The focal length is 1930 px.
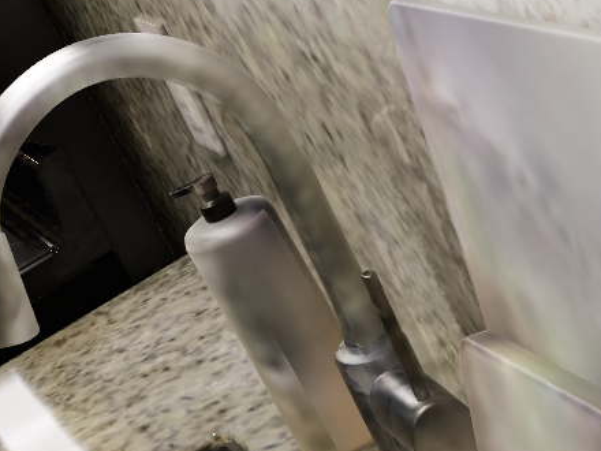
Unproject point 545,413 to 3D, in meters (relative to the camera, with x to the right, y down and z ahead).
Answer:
(0.122, 0.093, 0.960)

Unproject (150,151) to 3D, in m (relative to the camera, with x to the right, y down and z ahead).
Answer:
(-0.141, -0.070, 1.810)

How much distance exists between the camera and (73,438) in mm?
1548

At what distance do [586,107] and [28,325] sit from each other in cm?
40.4

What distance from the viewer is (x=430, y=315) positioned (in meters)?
1.253

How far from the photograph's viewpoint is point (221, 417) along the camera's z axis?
4.773 ft

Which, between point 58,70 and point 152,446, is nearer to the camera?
point 58,70

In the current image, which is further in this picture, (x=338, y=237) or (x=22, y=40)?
(x=22, y=40)

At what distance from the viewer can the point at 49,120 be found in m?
1.760

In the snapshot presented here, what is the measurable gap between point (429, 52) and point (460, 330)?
0.980ft

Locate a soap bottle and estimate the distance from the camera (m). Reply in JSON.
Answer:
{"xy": [239, 256], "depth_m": 1.253}

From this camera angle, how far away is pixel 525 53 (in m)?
0.851

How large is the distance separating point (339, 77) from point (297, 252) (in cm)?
17.0

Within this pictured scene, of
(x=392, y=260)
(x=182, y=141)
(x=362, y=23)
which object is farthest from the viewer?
(x=182, y=141)

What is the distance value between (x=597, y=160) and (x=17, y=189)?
1180mm

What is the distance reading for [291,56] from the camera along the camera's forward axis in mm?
1218

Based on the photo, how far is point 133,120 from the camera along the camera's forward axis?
1.808 metres

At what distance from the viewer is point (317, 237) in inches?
45.21
